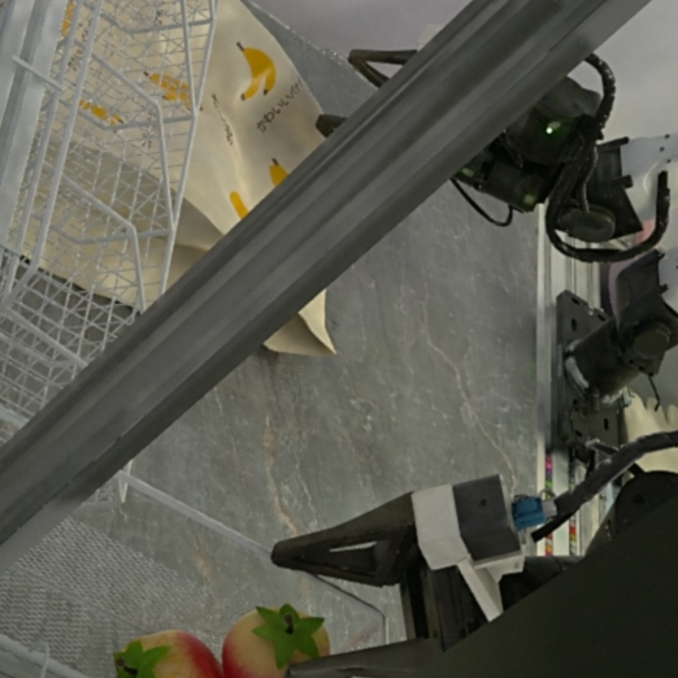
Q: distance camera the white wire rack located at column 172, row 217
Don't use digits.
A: one hundred thirty-five centimetres
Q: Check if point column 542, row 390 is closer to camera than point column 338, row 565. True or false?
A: false
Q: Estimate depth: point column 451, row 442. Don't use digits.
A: one hundred ninety-five centimetres
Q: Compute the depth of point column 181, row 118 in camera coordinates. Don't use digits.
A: one hundred forty-four centimetres
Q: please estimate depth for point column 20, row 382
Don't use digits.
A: one hundred sixty-four centimetres
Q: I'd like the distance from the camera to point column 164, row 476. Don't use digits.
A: one hundred sixty-nine centimetres
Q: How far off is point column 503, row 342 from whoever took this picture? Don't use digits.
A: two hundred nine centimetres
